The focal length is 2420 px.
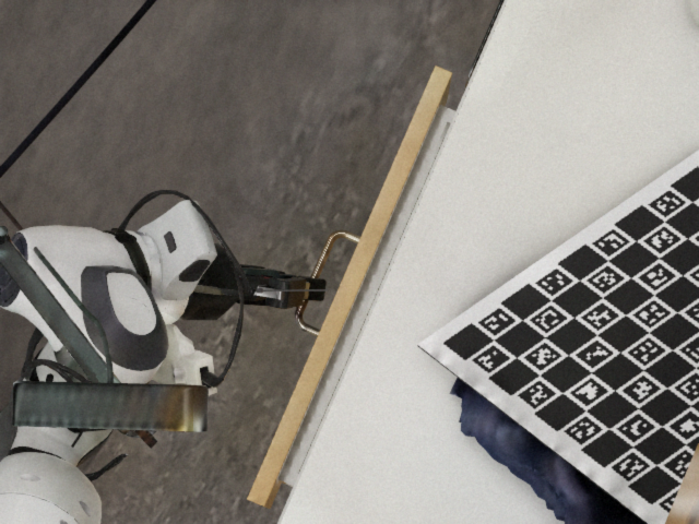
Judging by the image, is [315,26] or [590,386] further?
[315,26]

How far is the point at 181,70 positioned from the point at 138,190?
17.1 cm

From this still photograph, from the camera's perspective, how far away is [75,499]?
6.514 feet

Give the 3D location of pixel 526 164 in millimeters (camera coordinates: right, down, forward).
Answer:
(169, -93, 2312)

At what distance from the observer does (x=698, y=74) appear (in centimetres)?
232.1

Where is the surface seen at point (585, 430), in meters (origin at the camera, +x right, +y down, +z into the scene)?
(0.216, 0.154, 2.215)

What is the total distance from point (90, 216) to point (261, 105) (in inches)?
10.63

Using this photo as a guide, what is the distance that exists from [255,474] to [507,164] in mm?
959

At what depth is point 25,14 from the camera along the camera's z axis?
3.226m

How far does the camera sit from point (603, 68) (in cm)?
232.3

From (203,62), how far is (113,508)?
0.599m

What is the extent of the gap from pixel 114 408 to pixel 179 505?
51.07 inches

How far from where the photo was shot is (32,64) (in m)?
3.218

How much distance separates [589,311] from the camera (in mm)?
2253

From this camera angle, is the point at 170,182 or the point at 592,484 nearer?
the point at 592,484

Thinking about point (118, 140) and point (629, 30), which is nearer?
point (629, 30)

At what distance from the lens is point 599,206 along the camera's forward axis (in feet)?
7.569

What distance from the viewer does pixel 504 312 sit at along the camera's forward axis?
2.259 m

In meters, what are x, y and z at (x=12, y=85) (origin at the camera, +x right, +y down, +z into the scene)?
(-0.447, -0.234, 3.215)

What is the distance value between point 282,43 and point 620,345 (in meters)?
1.100

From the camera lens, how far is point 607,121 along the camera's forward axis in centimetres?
231.6
